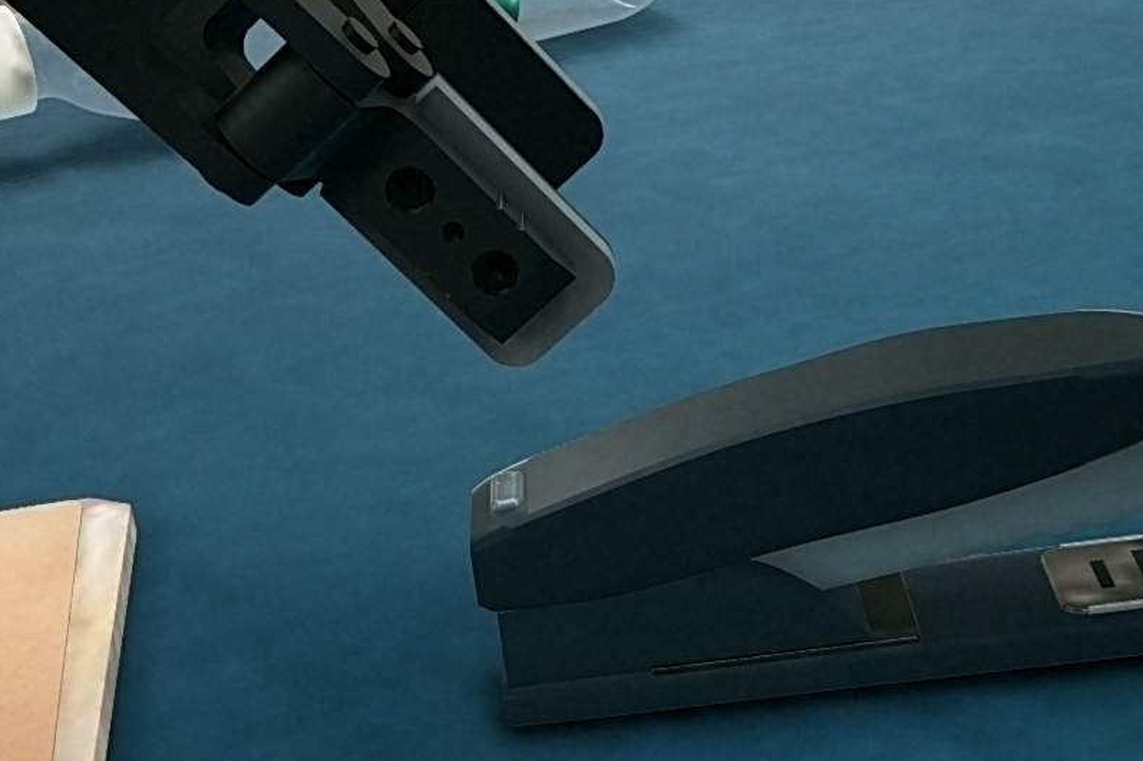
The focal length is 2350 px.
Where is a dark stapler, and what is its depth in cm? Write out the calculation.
Location: (763, 545)
Edges: (825, 354), (863, 686)
Span in the image = sqrt((863 - 825)^2 + (686 - 354)^2) = 334 px
Physical span ≈ 5.4 cm
Distance = focal length * physical span / span in the image = 2350 * 5.4 / 334 = 38.0 cm
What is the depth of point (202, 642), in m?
0.421
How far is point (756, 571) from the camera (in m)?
0.374
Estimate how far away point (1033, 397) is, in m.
0.361
